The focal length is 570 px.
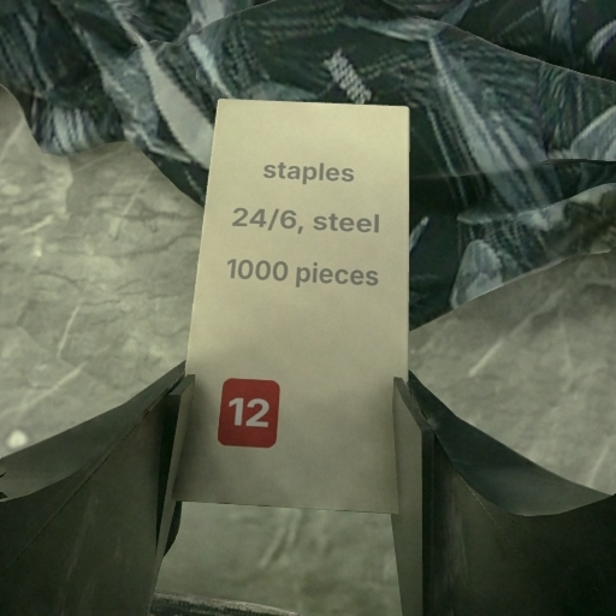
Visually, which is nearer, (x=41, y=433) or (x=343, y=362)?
(x=343, y=362)

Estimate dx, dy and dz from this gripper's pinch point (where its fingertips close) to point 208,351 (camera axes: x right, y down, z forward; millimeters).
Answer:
(-21, -2, -9)

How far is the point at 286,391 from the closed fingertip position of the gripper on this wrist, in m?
0.014

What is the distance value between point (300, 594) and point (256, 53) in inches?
10.54

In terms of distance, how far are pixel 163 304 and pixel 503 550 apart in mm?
260

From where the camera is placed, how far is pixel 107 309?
0.307 meters

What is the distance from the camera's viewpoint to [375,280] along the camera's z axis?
0.458 ft

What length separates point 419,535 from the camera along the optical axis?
0.334 ft

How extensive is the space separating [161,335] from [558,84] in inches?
8.54

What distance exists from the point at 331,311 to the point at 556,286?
20.2cm

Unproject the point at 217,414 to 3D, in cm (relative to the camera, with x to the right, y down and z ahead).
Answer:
(-2.1, 2.4, 13.0)

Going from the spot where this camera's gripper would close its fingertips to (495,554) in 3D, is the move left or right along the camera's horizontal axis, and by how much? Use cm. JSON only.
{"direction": "right", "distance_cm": 2.6}

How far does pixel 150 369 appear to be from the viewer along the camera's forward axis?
0.306m

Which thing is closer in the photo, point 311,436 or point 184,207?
point 311,436

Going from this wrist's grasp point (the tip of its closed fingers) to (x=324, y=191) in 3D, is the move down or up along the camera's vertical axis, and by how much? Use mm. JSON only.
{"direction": "up", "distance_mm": 42}

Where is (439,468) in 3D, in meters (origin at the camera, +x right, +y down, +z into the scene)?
(0.023, 0.028, 0.099)

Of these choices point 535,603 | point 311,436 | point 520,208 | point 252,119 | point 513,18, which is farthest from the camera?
point 520,208

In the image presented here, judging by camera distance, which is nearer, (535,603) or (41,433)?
(535,603)

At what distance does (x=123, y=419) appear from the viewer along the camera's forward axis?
10.0 cm

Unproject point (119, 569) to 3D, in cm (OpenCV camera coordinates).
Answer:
(-3.2, 4.5, 9.9)

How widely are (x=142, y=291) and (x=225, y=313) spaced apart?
0.182 m

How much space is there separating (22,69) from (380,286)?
23.9 cm

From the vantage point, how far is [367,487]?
0.125 metres

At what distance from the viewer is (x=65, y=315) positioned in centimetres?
30.8

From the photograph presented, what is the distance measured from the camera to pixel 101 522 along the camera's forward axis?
0.089m

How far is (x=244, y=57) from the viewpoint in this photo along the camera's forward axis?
244 mm

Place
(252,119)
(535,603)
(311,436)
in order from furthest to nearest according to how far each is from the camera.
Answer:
1. (252,119)
2. (311,436)
3. (535,603)
